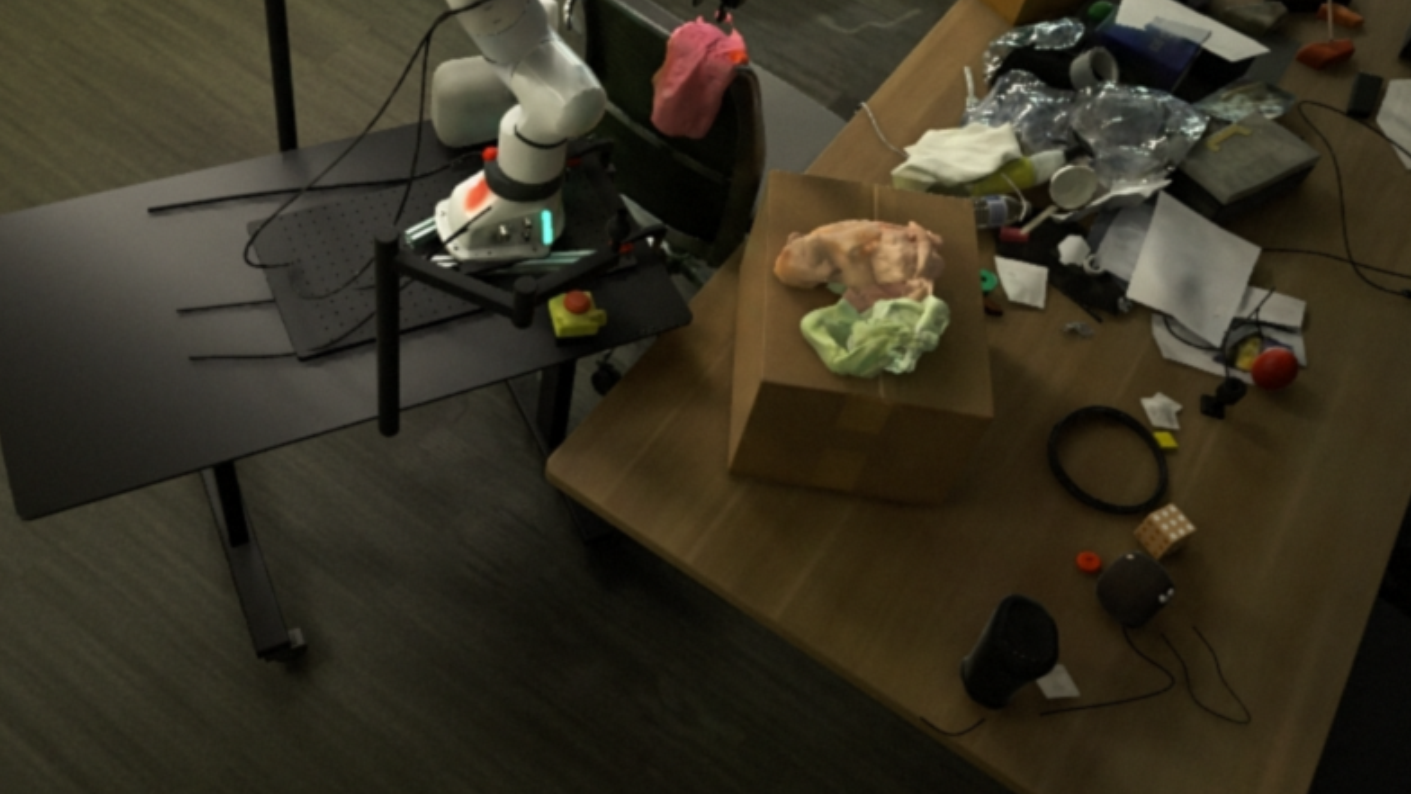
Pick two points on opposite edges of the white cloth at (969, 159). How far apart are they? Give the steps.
True size ≈ 24.8 cm
Opposite edges: (890, 173), (1020, 151)
Apparent size = √((1020 - 890)² + (173 - 151)²) = 132 px
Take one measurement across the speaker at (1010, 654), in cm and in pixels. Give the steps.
True size ≈ 10.9 cm
Opposite edges: (980, 635), (1044, 676)
Apparent size = √((1044 - 980)² + (676 - 635)²) = 76 px
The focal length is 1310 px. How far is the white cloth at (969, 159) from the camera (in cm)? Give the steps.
Depth = focal length × true size / apparent size = 1310 × 24.8 / 132 = 246.1 cm
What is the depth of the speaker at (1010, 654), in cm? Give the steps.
Depth = focal length × true size / apparent size = 1310 × 10.9 / 76 = 187.9 cm
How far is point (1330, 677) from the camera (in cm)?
203.4
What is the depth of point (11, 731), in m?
2.496
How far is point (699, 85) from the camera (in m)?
2.320
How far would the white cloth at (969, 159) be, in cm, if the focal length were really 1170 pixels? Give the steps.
Depth = focal length × true size / apparent size = 1170 × 24.8 / 132 = 219.8 cm
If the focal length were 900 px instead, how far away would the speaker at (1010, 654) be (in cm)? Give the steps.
Depth = focal length × true size / apparent size = 900 × 10.9 / 76 = 129.1 cm
